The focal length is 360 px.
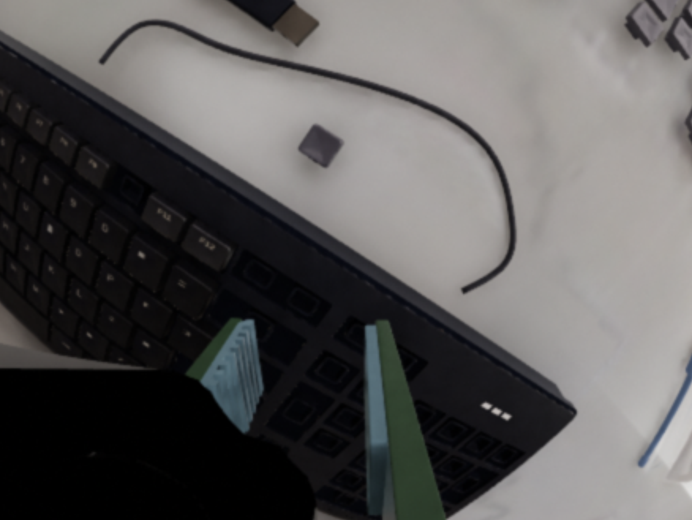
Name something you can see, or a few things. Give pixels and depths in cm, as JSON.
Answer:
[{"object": "keycap", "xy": [315, 141], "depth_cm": 12.0}]

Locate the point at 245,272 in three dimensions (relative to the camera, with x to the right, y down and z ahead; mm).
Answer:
(-35, 4, 124)

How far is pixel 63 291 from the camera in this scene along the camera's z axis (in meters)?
0.127

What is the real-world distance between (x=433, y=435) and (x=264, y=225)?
0.394 ft

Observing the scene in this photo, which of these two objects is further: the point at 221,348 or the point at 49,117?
the point at 49,117

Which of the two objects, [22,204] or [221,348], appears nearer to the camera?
[221,348]

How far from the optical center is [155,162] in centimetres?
11.1

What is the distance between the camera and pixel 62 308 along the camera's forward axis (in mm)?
131

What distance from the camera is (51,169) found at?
11.0cm

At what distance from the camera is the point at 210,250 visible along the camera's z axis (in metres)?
0.118

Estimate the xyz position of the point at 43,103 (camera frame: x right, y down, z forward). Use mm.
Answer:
(-125, -66, 104)

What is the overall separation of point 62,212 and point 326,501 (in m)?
0.191

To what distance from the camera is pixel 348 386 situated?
13.6 centimetres

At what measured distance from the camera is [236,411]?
0.080 m

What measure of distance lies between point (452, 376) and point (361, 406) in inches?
1.53

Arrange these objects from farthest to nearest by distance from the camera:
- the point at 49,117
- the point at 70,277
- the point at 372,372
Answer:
the point at 70,277 > the point at 49,117 > the point at 372,372

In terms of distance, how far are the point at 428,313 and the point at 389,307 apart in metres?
0.015

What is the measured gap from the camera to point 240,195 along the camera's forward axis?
0.115 metres
